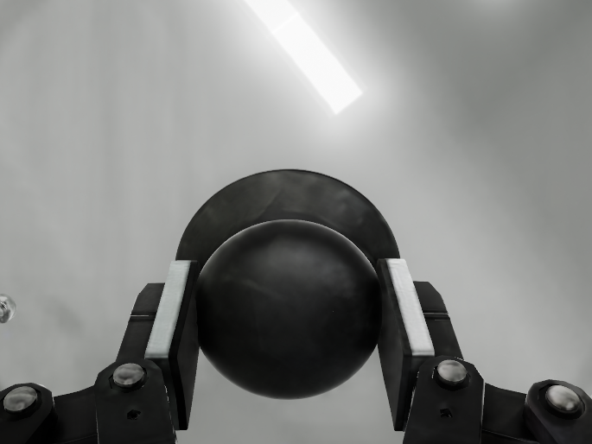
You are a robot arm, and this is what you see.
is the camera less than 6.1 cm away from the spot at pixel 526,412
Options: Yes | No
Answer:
No
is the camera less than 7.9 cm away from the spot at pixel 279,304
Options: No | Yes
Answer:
No
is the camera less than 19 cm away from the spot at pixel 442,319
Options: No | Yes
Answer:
Yes
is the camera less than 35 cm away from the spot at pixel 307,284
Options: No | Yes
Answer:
Yes
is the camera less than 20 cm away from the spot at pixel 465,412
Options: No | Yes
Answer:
Yes
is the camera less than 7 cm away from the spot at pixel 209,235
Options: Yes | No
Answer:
No
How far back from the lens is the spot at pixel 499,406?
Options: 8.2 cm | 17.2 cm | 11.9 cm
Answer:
11.9 cm
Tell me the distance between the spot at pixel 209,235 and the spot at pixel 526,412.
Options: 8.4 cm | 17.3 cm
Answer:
8.4 cm
